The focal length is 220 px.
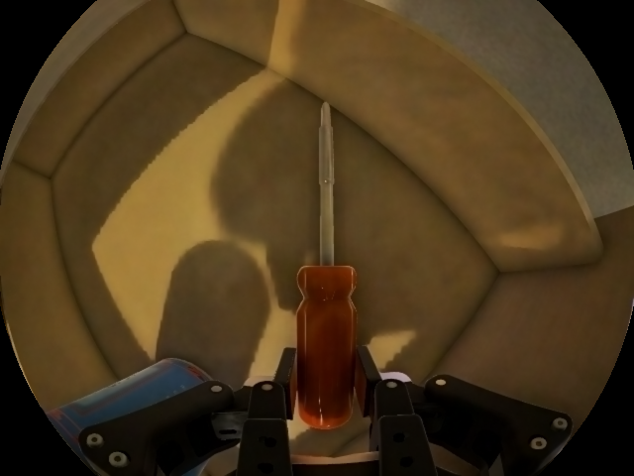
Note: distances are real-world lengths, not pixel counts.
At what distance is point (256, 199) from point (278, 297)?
0.217 feet

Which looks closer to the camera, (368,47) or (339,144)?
(368,47)

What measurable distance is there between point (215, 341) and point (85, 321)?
165 millimetres

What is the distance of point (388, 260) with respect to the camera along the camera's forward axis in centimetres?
13.8

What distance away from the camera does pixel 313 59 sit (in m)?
0.124

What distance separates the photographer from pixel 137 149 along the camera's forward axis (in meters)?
0.154

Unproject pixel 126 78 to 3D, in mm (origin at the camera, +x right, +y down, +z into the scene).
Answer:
(-274, -228, 176)

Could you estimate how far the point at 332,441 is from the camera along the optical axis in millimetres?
116

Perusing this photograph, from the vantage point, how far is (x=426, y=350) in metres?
0.128

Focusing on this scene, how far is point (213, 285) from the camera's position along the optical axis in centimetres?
13.5

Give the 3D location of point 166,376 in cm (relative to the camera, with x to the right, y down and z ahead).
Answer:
(-9.1, 8.4, 9.6)

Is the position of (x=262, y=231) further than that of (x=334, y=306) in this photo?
Yes

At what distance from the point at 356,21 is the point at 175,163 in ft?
0.535

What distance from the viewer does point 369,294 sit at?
0.443 feet

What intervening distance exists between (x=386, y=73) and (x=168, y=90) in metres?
0.221

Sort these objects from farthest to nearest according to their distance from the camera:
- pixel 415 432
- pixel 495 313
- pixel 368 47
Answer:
pixel 495 313 > pixel 368 47 > pixel 415 432

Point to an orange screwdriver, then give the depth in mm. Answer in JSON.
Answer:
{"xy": [333, 314], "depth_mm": 92}

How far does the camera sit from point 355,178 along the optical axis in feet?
0.484
